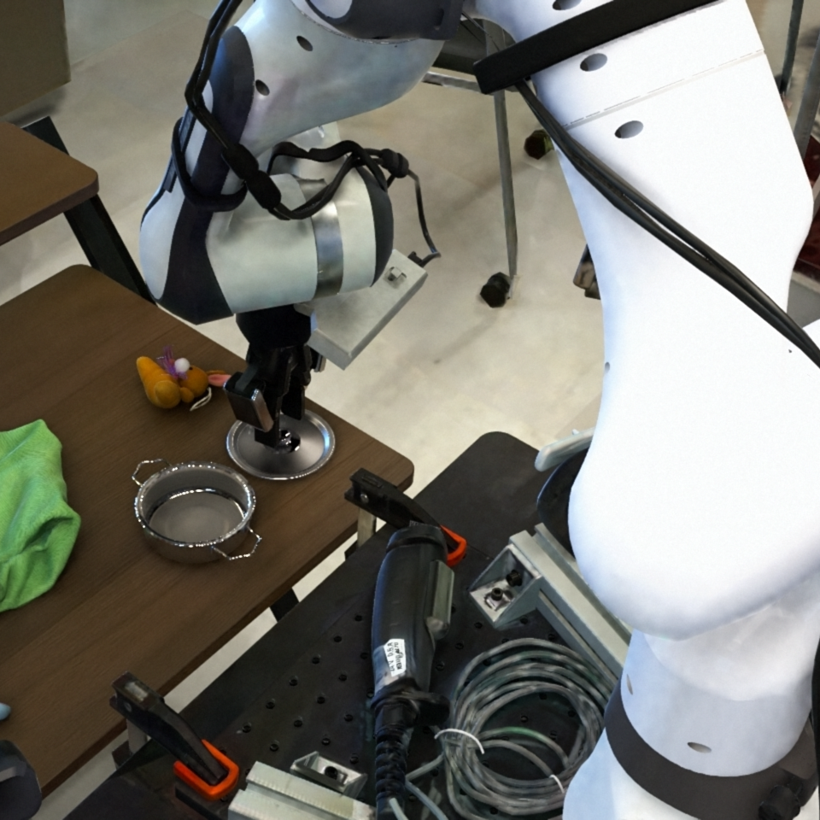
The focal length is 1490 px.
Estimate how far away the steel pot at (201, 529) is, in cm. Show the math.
True size ≈ 9.8 cm
Edge pixels: (136, 514), (255, 504)
Size in the image = √((255 - 136)² + (514 - 504)²) = 119 px
Distance = focal length · true size / size in the image = 1490 · 9.8 / 119 = 122.7 cm
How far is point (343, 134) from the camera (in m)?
3.07
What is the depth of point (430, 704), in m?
1.01
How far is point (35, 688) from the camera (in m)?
1.15
